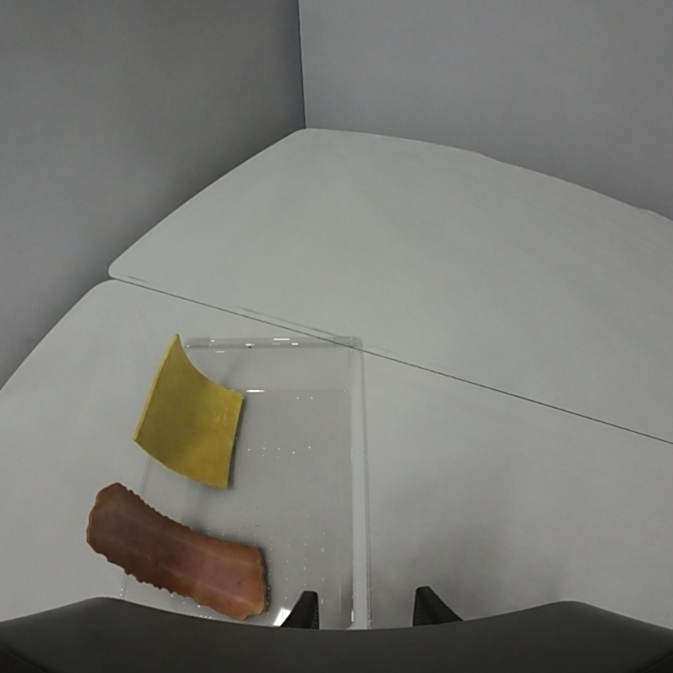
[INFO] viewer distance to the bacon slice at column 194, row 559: 19.4 cm.
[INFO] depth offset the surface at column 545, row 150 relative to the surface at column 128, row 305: 23.9 cm.
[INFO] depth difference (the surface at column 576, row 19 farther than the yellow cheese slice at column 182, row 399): 15.4 cm.
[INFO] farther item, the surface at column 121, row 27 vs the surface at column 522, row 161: The surface at column 522, row 161.
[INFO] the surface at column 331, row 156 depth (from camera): 64.1 cm.
